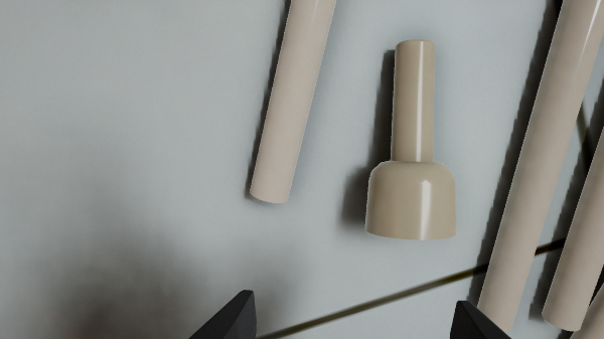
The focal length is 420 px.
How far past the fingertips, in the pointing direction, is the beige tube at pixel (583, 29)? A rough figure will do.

11cm

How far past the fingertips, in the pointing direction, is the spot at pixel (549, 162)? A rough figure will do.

10cm

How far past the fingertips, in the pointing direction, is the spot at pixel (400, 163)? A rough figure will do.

8cm

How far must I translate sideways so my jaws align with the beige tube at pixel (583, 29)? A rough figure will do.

right 10cm

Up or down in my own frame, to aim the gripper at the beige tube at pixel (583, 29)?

up

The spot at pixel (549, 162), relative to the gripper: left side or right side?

right

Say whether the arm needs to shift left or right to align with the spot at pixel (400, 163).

right

